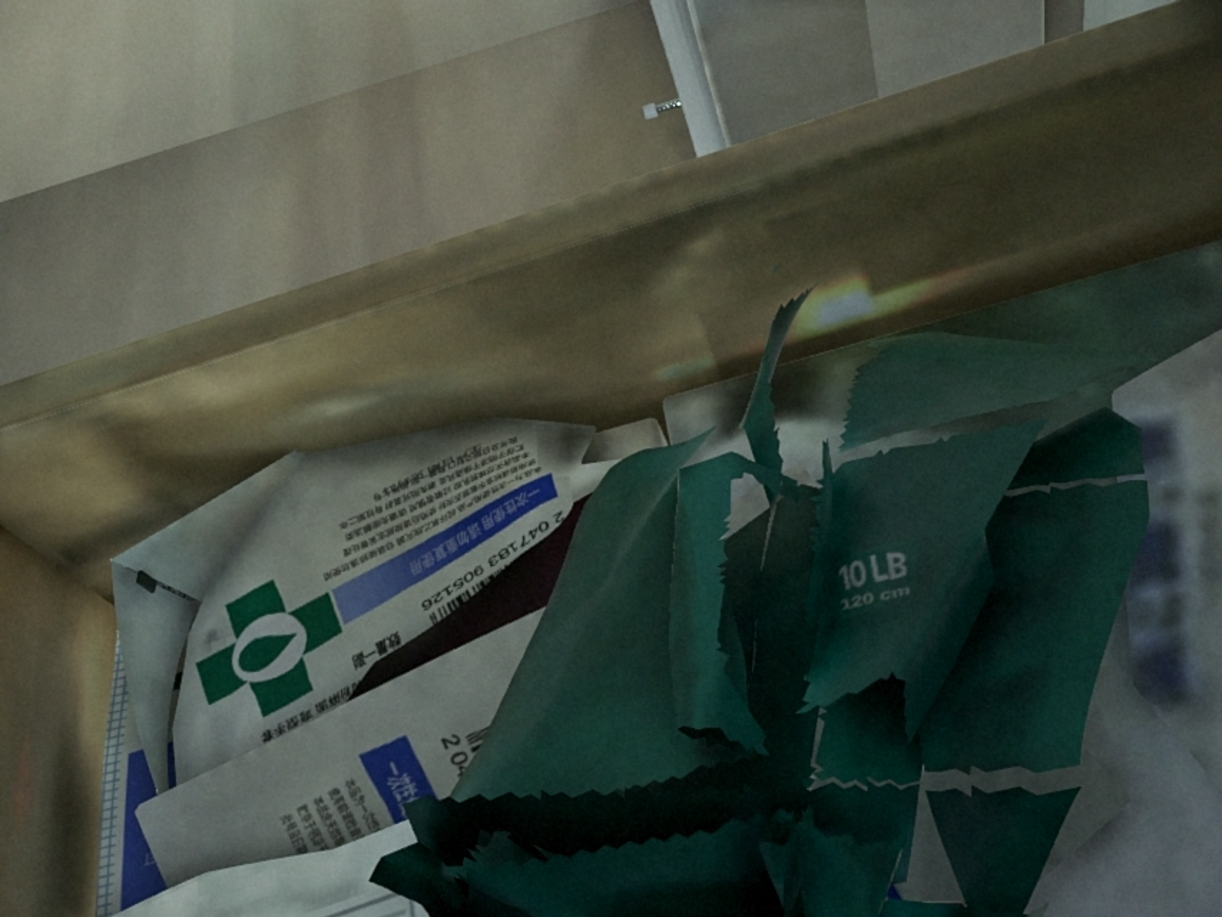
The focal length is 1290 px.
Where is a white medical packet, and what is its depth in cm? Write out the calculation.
Pixel: (456, 513)
Edge pixels: (129, 690), (575, 424)
Size in the image = √((575 - 129)² + (690 - 424)²) = 519 px
Real size ≈ 13.1 cm
Depth = focal length × real size / size in the image = 1290 × 13.1 / 519 = 32.6 cm
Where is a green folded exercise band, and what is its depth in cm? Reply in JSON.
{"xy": [676, 913], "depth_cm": 18.0}
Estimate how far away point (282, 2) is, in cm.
181.1
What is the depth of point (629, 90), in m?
1.569
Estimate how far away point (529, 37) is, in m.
1.660
